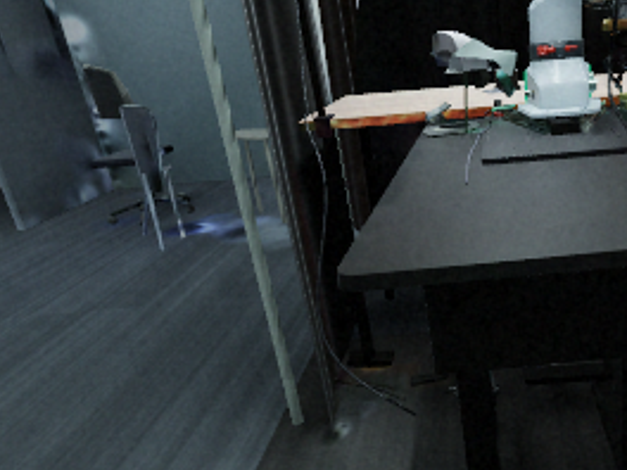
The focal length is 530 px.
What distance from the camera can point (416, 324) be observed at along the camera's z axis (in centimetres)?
205.5

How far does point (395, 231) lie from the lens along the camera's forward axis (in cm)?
65.6

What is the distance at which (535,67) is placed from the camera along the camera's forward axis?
3.248ft

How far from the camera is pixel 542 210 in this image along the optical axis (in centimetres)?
61.8

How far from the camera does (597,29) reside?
1.927 m

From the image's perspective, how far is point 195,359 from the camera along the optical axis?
2.239 metres

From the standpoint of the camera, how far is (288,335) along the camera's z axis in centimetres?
222.7

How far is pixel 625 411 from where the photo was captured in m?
0.964

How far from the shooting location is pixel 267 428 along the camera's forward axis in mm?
1743
